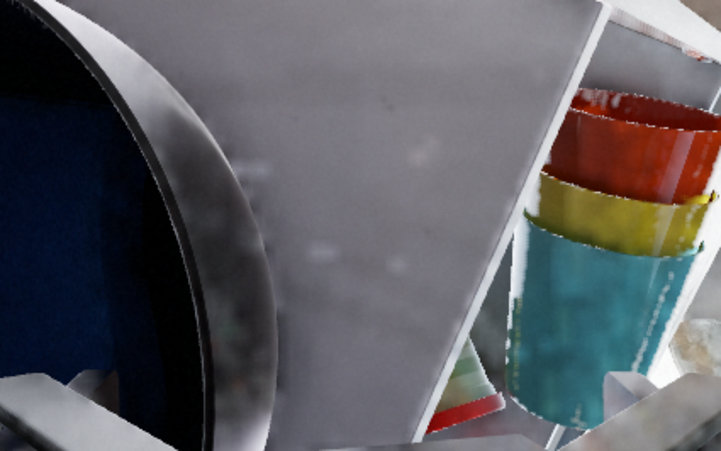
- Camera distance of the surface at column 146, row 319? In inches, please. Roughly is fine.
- approximately 10 inches
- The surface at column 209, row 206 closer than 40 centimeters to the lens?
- yes
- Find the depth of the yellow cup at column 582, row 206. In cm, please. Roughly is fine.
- approximately 38 centimeters
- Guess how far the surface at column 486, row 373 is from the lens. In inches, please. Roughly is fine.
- approximately 19 inches
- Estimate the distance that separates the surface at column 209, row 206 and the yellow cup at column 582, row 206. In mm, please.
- approximately 221 millimeters
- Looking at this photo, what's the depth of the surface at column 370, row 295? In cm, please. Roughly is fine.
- approximately 24 centimeters
